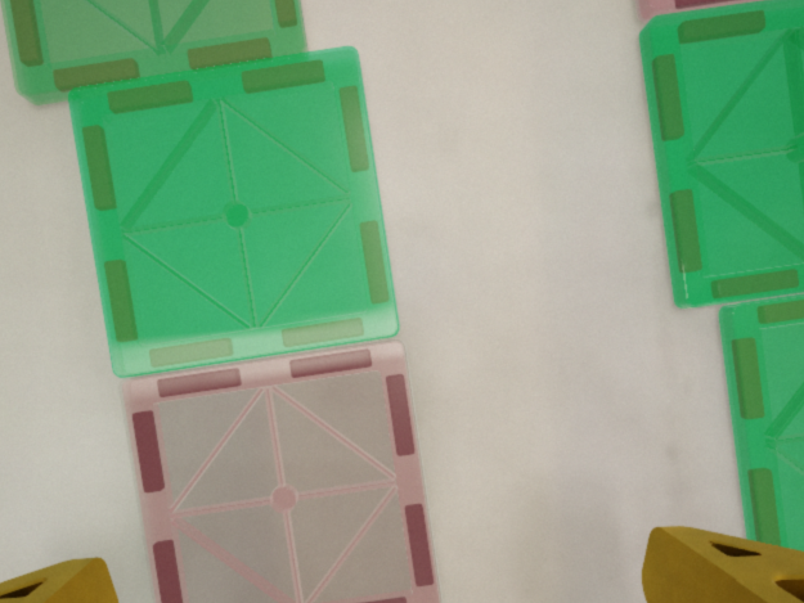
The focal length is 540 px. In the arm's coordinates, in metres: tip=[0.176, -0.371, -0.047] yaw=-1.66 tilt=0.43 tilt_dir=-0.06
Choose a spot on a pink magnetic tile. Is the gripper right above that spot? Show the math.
Pink magnetic tile: at (323, 523)
Where the gripper would land: (378, 489)
Gap right in the picture: about -0.014 m
Gap up in the picture: about -0.008 m
Picture right, in the arm's axes = (cos(yaw), sin(yaw)) = (cos(-1.66), sin(-1.66)) = (-0.089, -0.996)
Picture up, in the arm's axes = (-sin(yaw), cos(yaw)) = (0.996, -0.089)
Move = gap right * picture right + gap up * picture up = -0.014 * (-0.089, -0.996) + (-0.008) * (0.996, -0.089) = (-0.007, 0.015) m
New position = tip + move = (0.176, -0.371) + (-0.007, 0.015) = (0.169, -0.356) m
Distance to move = sqrt((-0.007)^2 + 0.015^2) = 0.017 m
Lined up (within 0.02 m)? 0.017 < 0.02, so yes
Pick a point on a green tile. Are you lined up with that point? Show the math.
Green tile: at (242, 250)
Where the gripper would land: (378, 489)
Gap right in the picture: about -0.032 m
Gap up in the picture: about 0.062 m
Picture right, in the arm's axes = (cos(yaw), sin(yaw)) = (cos(-1.66), sin(-1.66)) = (-0.089, -0.996)
Picture up, in the arm's axes = (-sin(yaw), cos(yaw)) = (0.996, -0.089)
Move = gap right * picture right + gap up * picture up = -0.032 * (-0.089, -0.996) + 0.062 * (0.996, -0.089) = (0.065, 0.026) m
New position = tip + move = (0.176, -0.371) + (0.065, 0.026) = (0.241, -0.345) m
Distance to move = sqrt(0.065^2 + 0.026^2) = 0.070 m
Lined up (within 0.02 m)? 0.070 >= 0.02, so no
